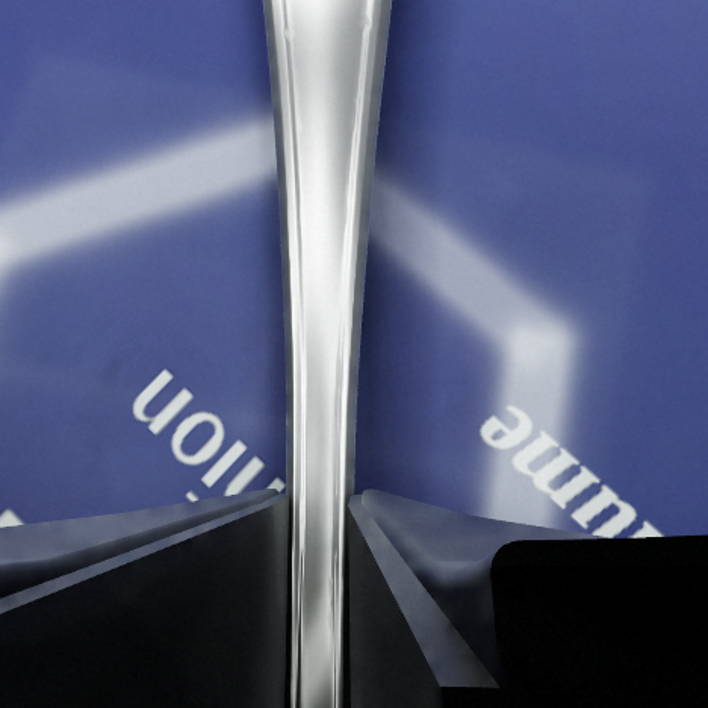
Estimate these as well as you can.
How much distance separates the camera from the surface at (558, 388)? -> 0.106 meters or so.
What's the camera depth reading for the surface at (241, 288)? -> Its depth is about 0.109 meters.
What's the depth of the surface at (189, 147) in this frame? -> It's roughly 0.113 meters from the lens.
